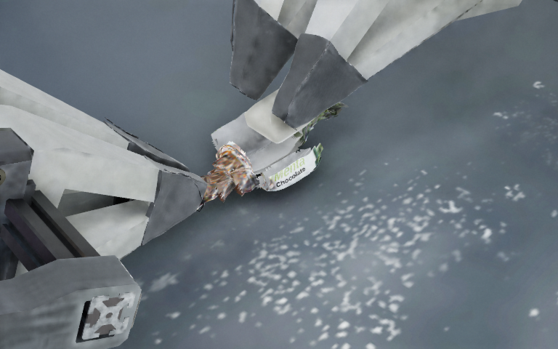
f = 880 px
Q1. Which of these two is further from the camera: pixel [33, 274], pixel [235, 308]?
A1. pixel [235, 308]

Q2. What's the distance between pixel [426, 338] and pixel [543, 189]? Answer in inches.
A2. 2.8 in

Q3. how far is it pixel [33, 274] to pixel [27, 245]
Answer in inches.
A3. 1.0 in

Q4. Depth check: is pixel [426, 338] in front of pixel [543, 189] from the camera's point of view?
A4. yes

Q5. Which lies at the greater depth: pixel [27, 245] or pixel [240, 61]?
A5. pixel [240, 61]

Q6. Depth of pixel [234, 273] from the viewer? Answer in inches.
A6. 10.7 in

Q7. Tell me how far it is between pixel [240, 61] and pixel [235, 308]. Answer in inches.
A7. 3.0 in

